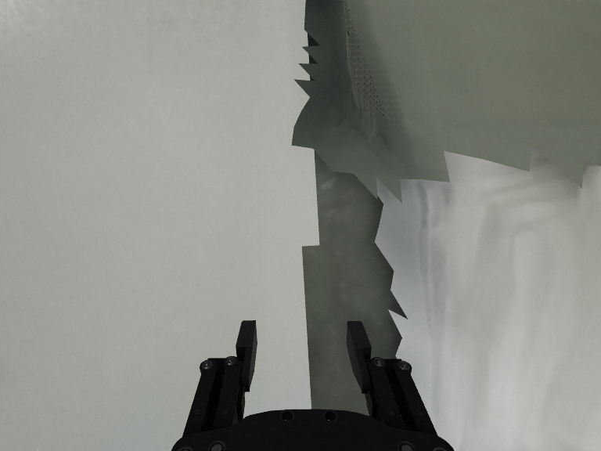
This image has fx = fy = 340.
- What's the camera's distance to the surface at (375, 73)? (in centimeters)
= 13
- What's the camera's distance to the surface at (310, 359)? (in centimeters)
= 20
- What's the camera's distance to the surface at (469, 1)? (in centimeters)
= 12
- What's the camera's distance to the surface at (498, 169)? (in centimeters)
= 17
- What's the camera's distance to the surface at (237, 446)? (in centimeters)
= 11
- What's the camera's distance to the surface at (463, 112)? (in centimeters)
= 13
